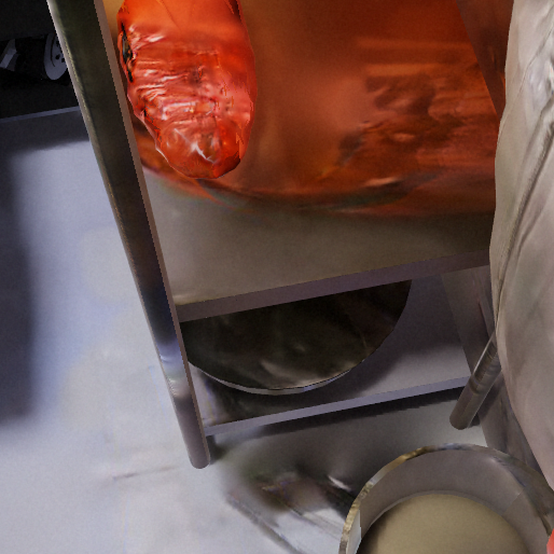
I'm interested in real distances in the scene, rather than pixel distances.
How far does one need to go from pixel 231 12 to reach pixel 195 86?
0.098 m

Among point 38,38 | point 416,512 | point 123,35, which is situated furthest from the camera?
point 38,38

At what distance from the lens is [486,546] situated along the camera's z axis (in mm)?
1076

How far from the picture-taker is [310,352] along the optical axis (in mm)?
1127

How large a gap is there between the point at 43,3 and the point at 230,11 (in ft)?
1.285

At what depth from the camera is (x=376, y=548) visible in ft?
3.556

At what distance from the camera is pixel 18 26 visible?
1238 millimetres

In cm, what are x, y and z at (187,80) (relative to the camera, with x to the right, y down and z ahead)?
(-8.5, -18.5, 92.6)

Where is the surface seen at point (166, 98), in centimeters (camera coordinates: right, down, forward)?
(-10.3, -16.7, 91.8)

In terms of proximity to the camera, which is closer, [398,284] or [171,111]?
[171,111]

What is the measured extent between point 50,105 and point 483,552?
831 millimetres

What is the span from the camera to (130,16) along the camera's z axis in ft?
3.178

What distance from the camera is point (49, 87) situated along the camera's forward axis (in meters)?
1.403

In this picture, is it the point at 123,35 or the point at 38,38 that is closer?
the point at 123,35

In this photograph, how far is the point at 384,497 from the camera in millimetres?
1057

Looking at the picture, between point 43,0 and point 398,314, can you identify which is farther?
point 43,0

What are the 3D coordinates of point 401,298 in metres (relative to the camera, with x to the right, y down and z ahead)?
(0.146, 0.025, 1.162)

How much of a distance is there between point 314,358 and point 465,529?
0.817ft

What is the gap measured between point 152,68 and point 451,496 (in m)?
0.574

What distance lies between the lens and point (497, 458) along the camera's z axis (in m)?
0.998

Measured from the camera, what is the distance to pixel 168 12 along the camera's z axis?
0.962 m

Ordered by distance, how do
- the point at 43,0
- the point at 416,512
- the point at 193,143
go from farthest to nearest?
the point at 43,0, the point at 416,512, the point at 193,143

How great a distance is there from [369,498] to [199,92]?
0.438 metres
